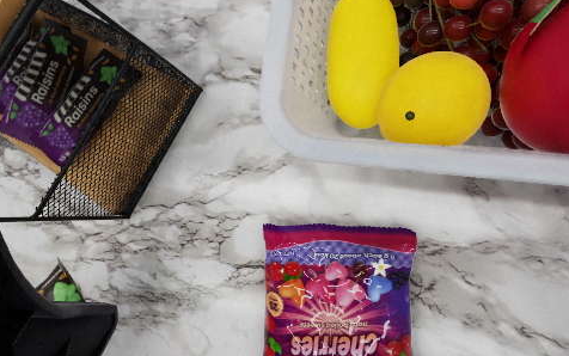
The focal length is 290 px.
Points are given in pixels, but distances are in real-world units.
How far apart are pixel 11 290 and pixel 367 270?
20.5 cm

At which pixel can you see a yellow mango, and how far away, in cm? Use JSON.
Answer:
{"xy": [354, 72], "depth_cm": 20.0}

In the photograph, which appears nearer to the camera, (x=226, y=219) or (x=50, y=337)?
(x=50, y=337)

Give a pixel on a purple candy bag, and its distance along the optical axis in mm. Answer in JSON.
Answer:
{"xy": [341, 353], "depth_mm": 225}

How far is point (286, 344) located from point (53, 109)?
0.35 meters

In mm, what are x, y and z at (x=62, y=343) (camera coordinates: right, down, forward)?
(-83, 62, 117)

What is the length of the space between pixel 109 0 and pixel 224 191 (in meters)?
0.30

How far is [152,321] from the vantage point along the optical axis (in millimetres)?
304

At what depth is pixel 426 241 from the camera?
244 millimetres

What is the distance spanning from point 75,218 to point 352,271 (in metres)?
0.24

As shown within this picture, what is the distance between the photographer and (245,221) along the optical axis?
289mm

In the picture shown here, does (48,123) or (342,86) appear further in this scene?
(48,123)

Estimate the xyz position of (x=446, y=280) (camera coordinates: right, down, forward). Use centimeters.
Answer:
(13.8, 8.6, 23.7)

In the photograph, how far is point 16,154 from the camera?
37.8 centimetres

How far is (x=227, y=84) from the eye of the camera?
31.2cm

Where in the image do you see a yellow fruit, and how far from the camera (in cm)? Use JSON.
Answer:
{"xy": [418, 115], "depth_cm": 16.4}

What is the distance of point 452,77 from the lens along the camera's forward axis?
160mm

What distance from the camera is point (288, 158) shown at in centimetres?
28.5

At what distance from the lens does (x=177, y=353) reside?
29.3 cm

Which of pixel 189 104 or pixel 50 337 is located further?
pixel 189 104
